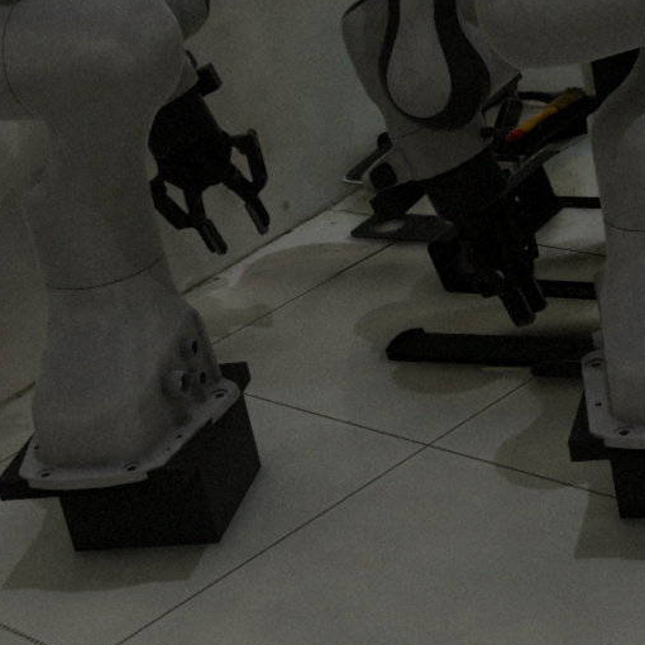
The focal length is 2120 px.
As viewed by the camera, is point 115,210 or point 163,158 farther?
point 163,158

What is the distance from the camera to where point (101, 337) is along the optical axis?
1.809 meters

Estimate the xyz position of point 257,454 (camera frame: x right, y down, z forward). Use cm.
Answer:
(-6.1, 12.4, 198.8)

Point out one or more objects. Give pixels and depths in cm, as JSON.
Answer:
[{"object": "long black panel", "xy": [447, 352], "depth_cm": 214.5}]

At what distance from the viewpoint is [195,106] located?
2161 millimetres

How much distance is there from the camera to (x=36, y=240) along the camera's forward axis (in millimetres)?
1821

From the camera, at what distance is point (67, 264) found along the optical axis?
1808 mm

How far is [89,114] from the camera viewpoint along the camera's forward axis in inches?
68.06

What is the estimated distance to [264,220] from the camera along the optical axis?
87.00 inches

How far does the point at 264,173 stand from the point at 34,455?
49.3cm

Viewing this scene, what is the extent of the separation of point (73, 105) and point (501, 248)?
48.1cm

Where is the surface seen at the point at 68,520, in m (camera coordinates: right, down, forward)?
(-0.228, 0.178, 1.905)

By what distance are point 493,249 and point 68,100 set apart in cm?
48.1

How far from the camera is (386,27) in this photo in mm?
1944

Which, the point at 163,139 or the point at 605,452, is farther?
the point at 163,139

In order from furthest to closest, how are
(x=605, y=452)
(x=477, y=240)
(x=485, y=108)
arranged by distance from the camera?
1. (x=485, y=108)
2. (x=477, y=240)
3. (x=605, y=452)

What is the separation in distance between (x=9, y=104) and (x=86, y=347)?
0.215 m

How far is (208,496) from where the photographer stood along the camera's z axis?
186.0 cm
